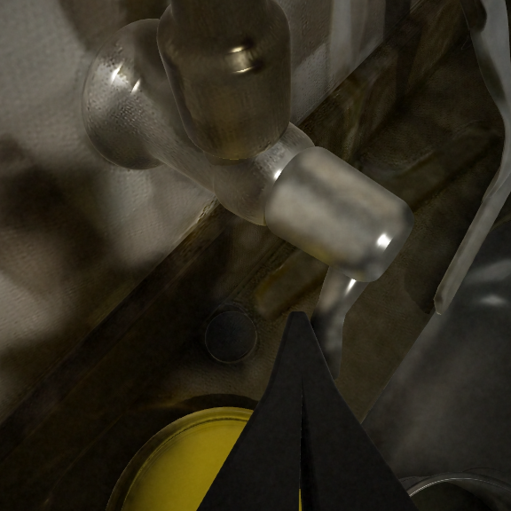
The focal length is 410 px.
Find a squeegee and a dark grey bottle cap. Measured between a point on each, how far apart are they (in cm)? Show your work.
Squeegee: at (483, 12), depth ~ 19.9 cm
Dark grey bottle cap: at (220, 339), depth ~ 24.0 cm
Gap across the image ~ 21.6 cm
Depth gap = 24.0 - 19.9 = 4.1 cm
Straight-line distance = sqrt(gap across the image**2 + depth gap**2) = sqrt(21.6**2 + 4.1**2) = 22.0 cm
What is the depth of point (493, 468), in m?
0.335
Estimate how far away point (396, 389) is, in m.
0.352
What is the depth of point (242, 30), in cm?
7.2
